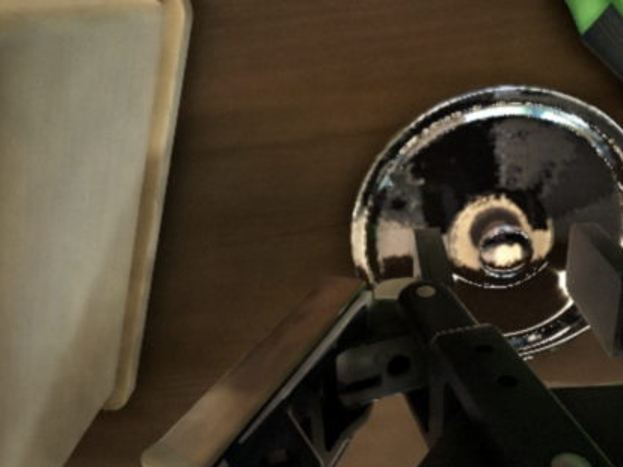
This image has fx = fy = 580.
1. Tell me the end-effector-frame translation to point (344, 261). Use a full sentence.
Your fingertips get to point (344, 261) if you move the hand 4.7 centimeters to the left, 1.4 centimeters down and 2.4 centimeters forward.
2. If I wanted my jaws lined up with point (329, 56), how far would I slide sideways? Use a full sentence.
Measured sideways from the fingers, the position of point (329, 56) is 5.1 centimeters to the left.
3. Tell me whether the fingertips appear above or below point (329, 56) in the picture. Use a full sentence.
In the picture, the fingertips are below point (329, 56).
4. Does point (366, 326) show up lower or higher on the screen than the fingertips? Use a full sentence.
Point (366, 326) is lower in the picture.
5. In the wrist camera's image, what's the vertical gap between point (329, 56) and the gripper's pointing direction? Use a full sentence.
The gripper's vertical error to point (329, 56), expressed in its own frame, is 5.2 centimeters up.
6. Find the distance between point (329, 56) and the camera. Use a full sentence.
The estimated depth of point (329, 56) from the camera is 16.8 centimeters.
